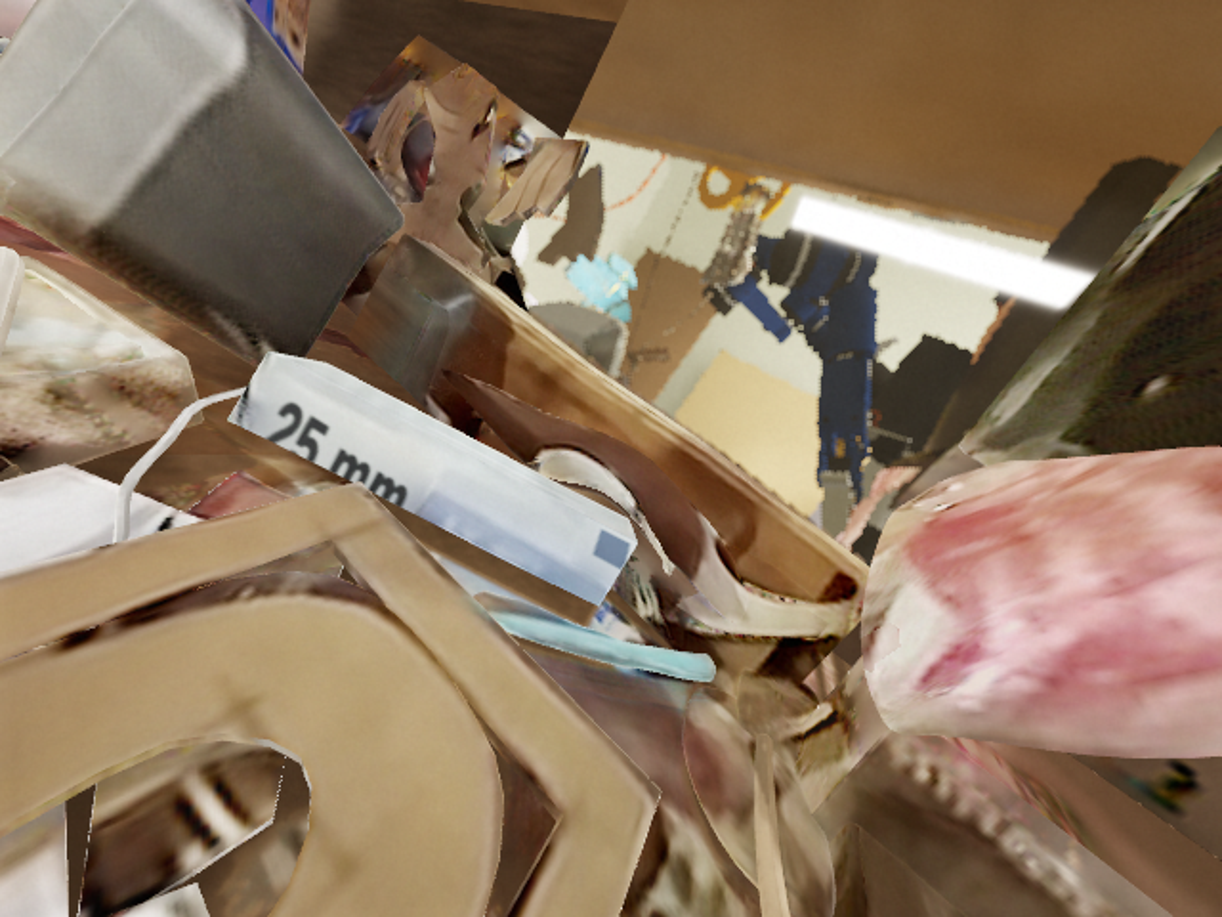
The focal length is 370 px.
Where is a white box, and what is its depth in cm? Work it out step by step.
Pixel: (314, 400)
Edge pixels: (252, 379), (624, 566)
Size in the image = √((624 - 252)² + (566 - 379)²) = 416 px
Real size ≈ 12.2 cm
Depth = focal length · real size / size in the image = 370 · 12.2 / 416 = 10.9 cm
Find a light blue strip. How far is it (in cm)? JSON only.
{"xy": [577, 637], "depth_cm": 11.2}
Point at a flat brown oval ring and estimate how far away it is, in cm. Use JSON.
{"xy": [325, 646], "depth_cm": 7.1}
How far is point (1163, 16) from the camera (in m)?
0.123
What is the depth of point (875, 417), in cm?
15.3
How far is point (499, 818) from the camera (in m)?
0.062
